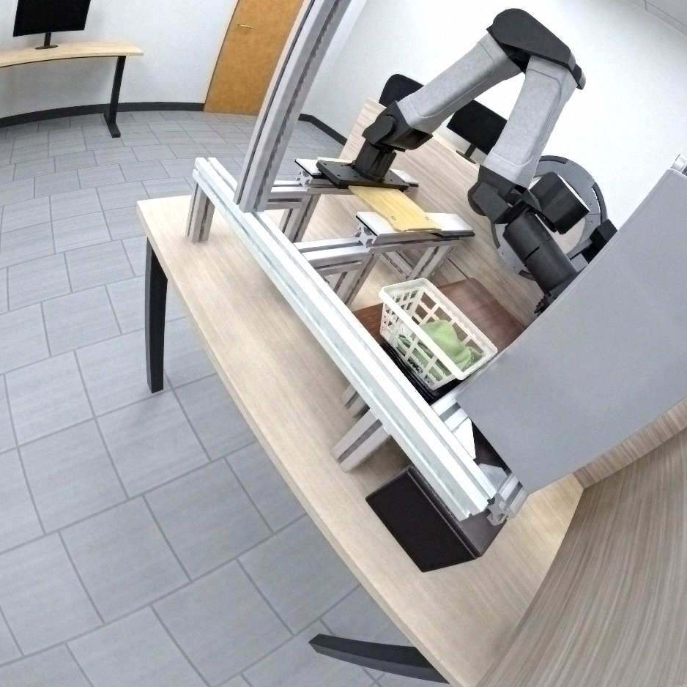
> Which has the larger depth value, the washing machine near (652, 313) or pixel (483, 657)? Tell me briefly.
Pixel (483, 657).
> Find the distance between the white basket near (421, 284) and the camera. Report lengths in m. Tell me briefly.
Close to 0.49 meters.
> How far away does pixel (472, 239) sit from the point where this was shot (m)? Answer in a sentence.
The camera is 0.72 meters from pixel (472, 239).
